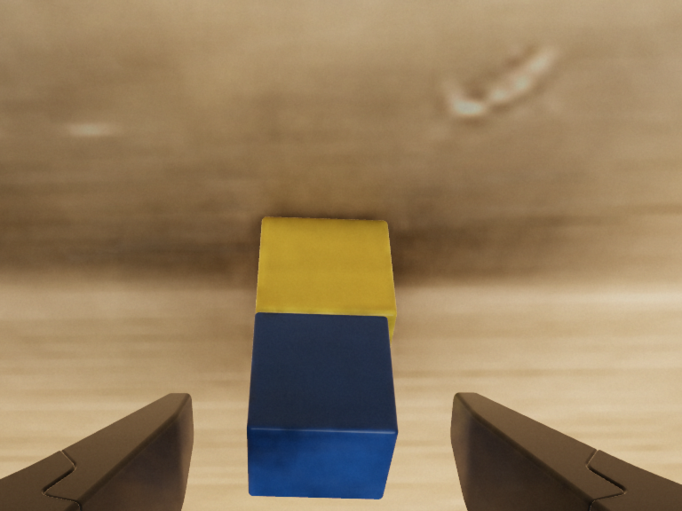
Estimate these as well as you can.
Query: Which of the yellow block at <290, 280> or the spot at pixel <355, 2> is the shorter distance from the camera?
Result: From the camera's viewpoint, the closer of the yellow block at <290, 280> and the spot at pixel <355, 2> is the spot at pixel <355, 2>.
Query: Tell me whether the spot at pixel <192, 62> is closer to the camera than the spot at pixel <206, 491>.
Result: Yep
Query: Is the separation between the spot at pixel <146, 288> and the camera under 33cm?
Result: Yep
Query: Need the closer of the blue cube at <312, 389> and the spot at pixel <124, 304> to the camera.
Result: Of the blue cube at <312, 389> and the spot at pixel <124, 304>, the camera is closer to the blue cube at <312, 389>.
Query: Depth estimate for the spot at pixel <8, 71>, please.
Result: The camera sees the spot at pixel <8, 71> at a depth of 13.5cm.
Query: how far the yellow block at <290, 280> from the spot at pixel <146, 288>
Result: The estimated distance from the spot at pixel <146, 288> to the yellow block at <290, 280> is 4.7cm.
Query: So how far away from us is the spot at pixel <392, 46> in this picture?
Result: The estimated depth of the spot at pixel <392, 46> from the camera is 13.5cm.
Query: Determine the distance from the spot at pixel <392, 46> to the spot at pixel <124, 304>.
Result: distance from the spot at pixel <392, 46> to the spot at pixel <124, 304> is roughly 9.2cm
